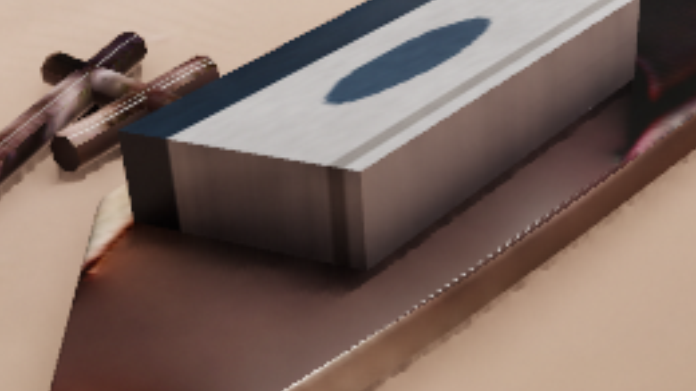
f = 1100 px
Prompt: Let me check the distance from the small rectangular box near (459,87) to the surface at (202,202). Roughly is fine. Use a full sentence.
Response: Taking depth into account, the small rectangular box near (459,87) and the surface at (202,202) are 5 cm apart.

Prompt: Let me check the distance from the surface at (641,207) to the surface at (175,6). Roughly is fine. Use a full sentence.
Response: Taking depth into account, the surface at (641,207) and the surface at (175,6) are 18 cm apart.

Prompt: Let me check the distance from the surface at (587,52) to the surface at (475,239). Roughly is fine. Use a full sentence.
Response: Taking depth into account, the surface at (587,52) and the surface at (475,239) are 6 cm apart.

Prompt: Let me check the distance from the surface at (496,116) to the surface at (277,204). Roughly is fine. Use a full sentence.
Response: Taking depth into account, the surface at (496,116) and the surface at (277,204) are 5 cm apart.

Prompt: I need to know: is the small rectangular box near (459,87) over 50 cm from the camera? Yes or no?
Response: no

